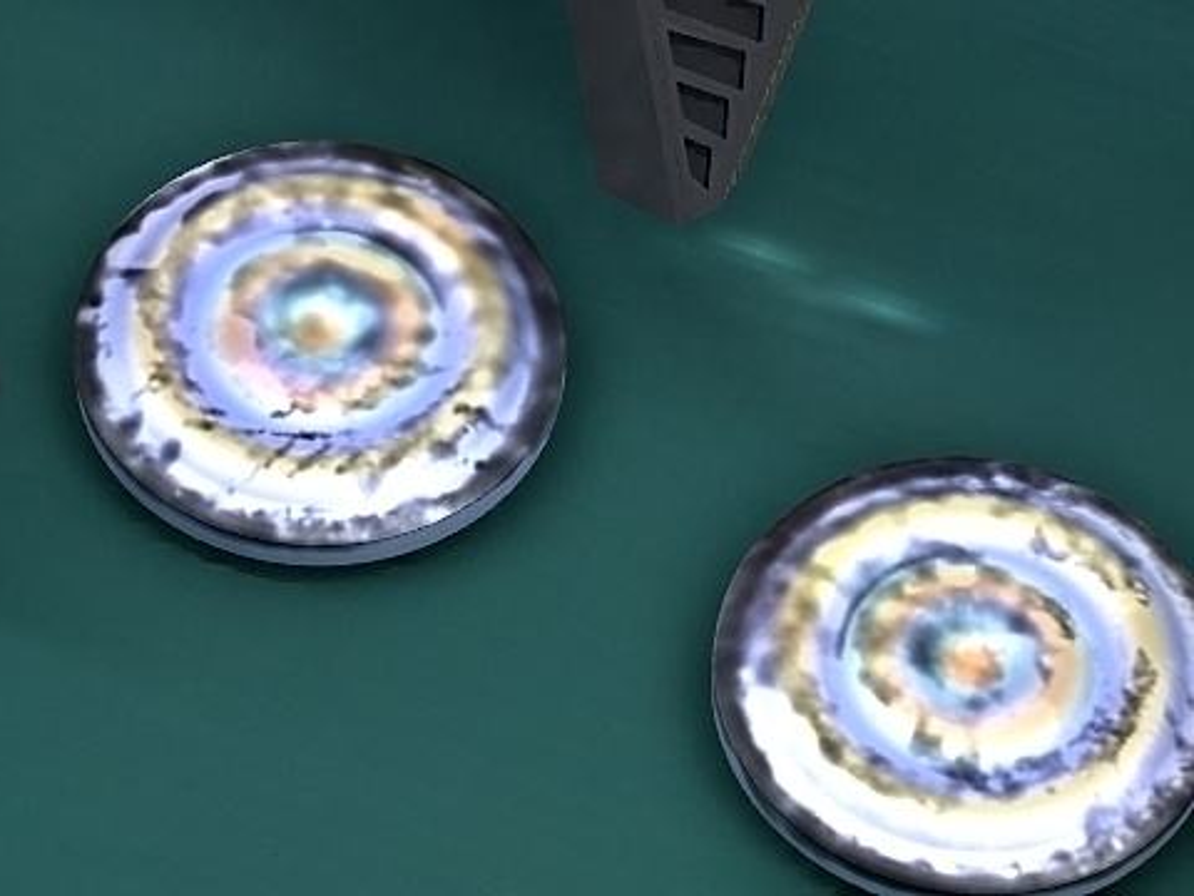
What is the distance between the camera and the silver disc at (232,329)?
51.6 cm
Planning a pinch grasp: is the silver disc at (232,329) narrower than the 9 cm finger gap? Answer yes or no.
Yes
